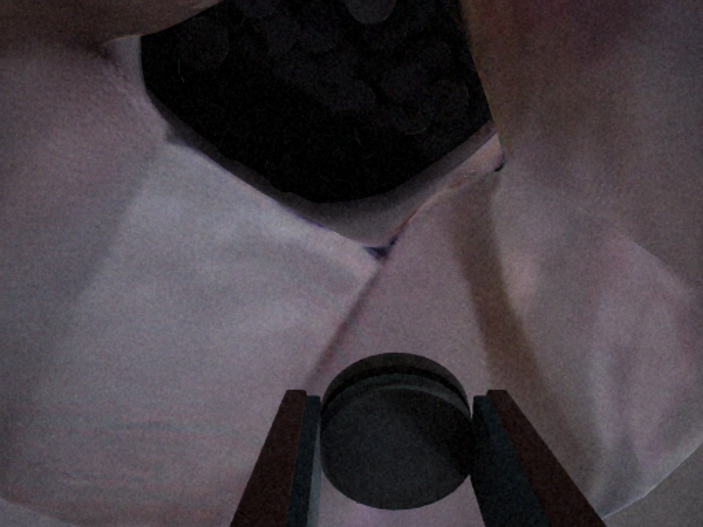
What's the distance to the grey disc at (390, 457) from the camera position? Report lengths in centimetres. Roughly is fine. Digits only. 15
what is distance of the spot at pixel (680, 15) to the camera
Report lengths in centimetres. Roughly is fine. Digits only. 24
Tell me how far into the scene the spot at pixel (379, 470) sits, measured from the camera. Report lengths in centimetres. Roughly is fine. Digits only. 15
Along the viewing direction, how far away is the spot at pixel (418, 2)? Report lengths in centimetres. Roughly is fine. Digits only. 47
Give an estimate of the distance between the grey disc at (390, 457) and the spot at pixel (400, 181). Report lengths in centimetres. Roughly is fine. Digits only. 41
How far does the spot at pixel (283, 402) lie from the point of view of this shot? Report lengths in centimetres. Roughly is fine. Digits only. 14
